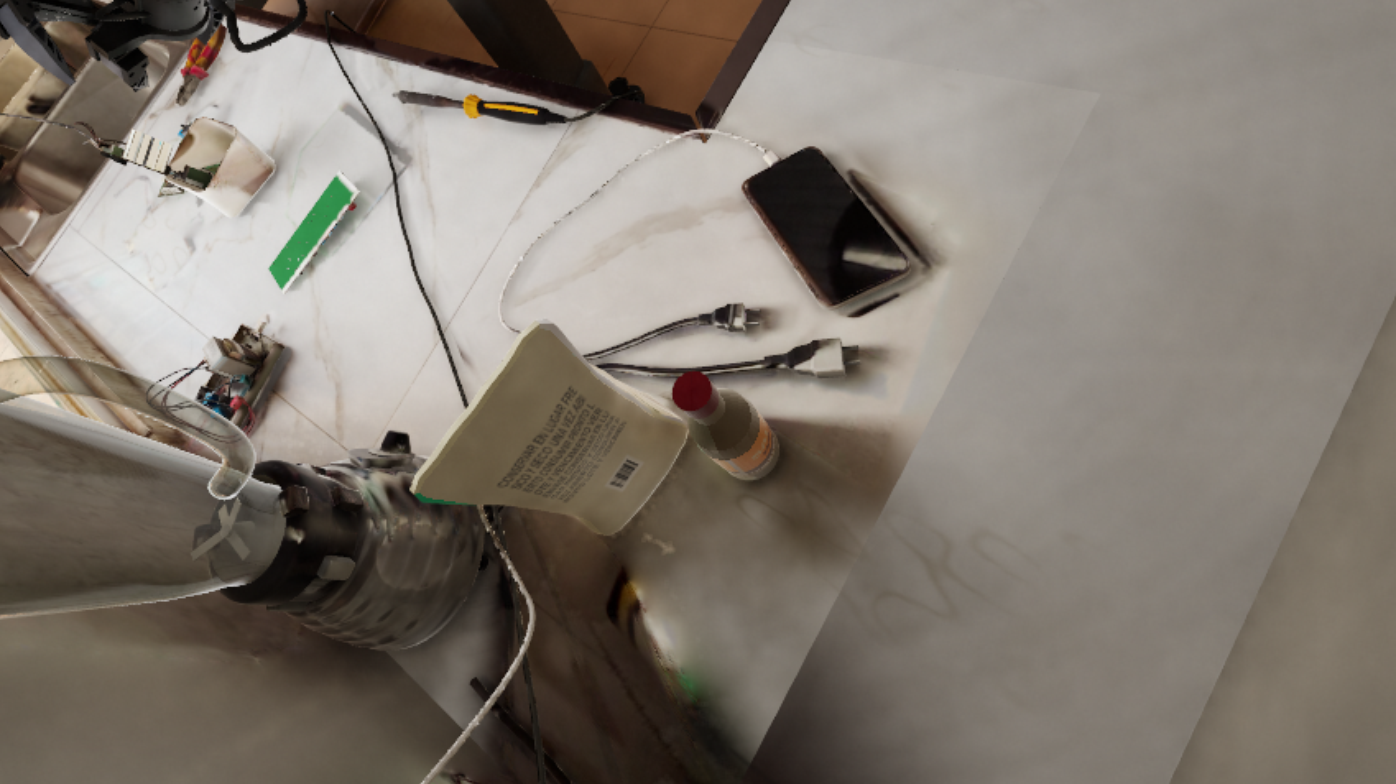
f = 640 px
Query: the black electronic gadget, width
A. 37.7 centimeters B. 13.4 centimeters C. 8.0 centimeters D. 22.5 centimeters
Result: C.
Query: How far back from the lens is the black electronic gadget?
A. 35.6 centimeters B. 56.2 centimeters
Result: B.
